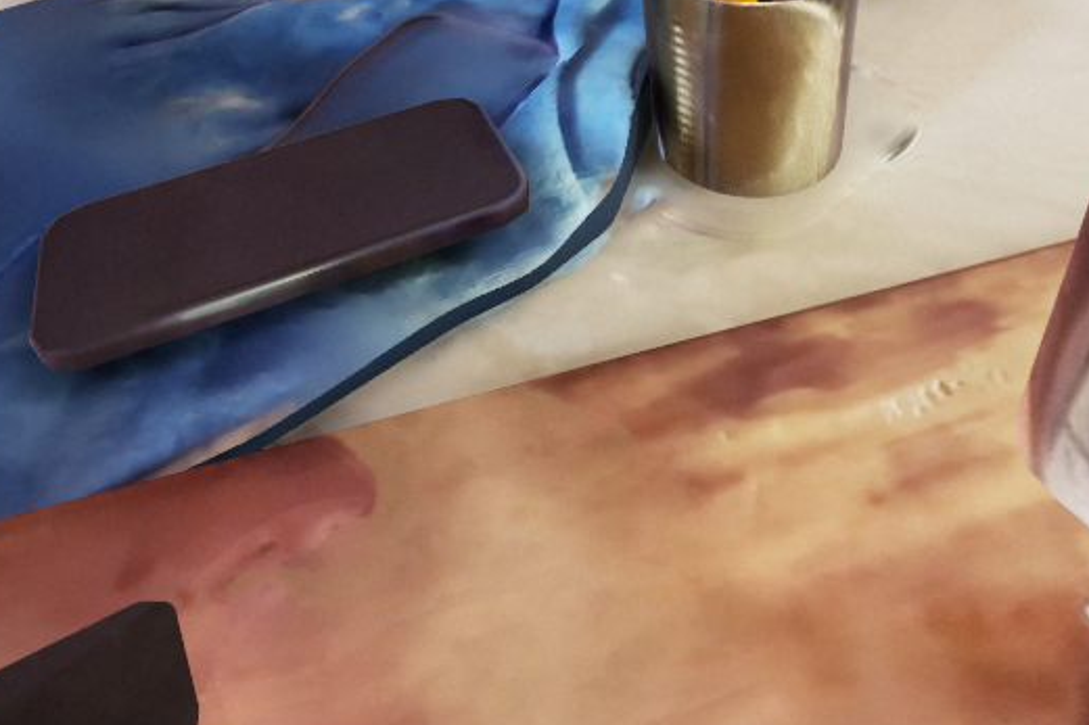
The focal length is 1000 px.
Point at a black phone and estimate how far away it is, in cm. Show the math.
Position in the image: (99, 283)
Endpoints: (33, 304), (505, 143)
Size in the image = sqrt((505 - 33)**2 + (304 - 143)**2) = 499 px
Physical size ~ 15.6 cm
Depth = focal length * physical size / size in the image = 1000 * 15.6 / 499 = 31.3 cm
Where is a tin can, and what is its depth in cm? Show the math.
Position in the image: (782, 88)
Endpoints: (646, 49), (852, 49)
Size in the image = 852 - 646 = 206 px
Physical size ~ 7.7 cm
Depth = focal length * physical size / size in the image = 1000 * 7.7 / 206 = 37.4 cm
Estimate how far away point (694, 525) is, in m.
0.268
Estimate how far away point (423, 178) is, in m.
0.344
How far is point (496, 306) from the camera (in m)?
0.349
